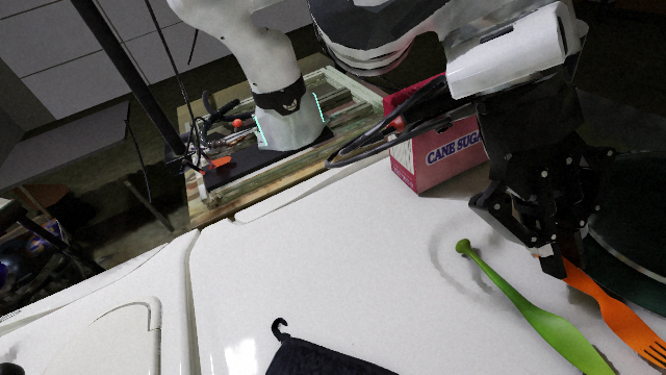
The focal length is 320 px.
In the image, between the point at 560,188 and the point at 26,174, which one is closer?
the point at 560,188

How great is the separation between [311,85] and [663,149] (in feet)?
2.89

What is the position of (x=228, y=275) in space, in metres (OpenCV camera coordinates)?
(-0.135, 0.114, 0.419)

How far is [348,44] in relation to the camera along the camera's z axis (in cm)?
24.0

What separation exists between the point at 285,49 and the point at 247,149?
265 millimetres

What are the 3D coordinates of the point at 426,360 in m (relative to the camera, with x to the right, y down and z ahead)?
(0.085, 0.159, 0.298)

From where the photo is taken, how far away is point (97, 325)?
39.3cm

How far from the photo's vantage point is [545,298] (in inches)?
12.37

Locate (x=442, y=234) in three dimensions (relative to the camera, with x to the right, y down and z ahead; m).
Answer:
(0.133, 0.057, 0.393)

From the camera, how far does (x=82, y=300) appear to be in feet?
1.47

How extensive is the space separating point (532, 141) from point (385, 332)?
22.0cm

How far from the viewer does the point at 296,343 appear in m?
0.33

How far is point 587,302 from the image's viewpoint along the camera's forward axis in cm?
30.3

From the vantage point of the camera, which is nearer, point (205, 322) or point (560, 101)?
point (560, 101)

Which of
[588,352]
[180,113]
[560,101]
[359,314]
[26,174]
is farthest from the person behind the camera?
[26,174]

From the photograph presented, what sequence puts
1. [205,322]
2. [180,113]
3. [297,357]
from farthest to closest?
[180,113], [205,322], [297,357]

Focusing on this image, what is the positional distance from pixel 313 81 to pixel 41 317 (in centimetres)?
89.8

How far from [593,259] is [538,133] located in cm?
17.2

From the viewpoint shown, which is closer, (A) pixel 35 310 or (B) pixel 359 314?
(B) pixel 359 314

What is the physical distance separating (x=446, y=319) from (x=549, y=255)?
111mm

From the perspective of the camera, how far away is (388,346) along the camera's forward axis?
1.030 feet

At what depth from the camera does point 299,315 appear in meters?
0.36

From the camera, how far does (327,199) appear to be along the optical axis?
481mm
